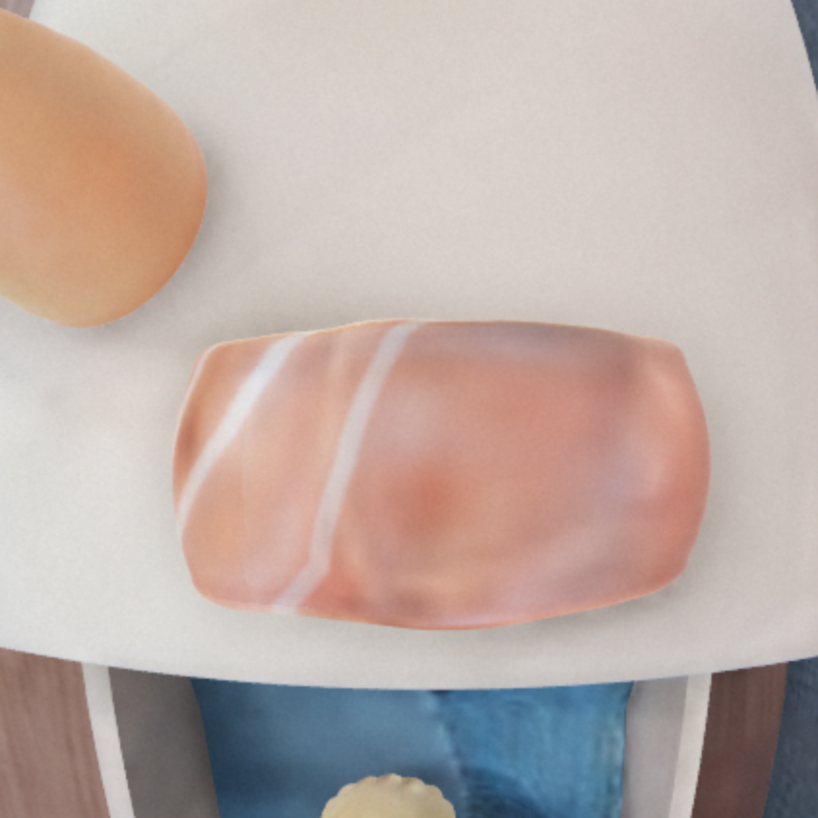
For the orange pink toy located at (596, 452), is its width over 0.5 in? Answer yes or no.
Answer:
Yes
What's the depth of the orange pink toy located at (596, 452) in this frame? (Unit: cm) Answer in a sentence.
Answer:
Measured from the camera, the orange pink toy located at (596, 452) is 5.3 cm away.
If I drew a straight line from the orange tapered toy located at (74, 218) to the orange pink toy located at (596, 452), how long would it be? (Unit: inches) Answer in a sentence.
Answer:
The orange tapered toy located at (74, 218) and the orange pink toy located at (596, 452) sit about 2.3 in from each other.
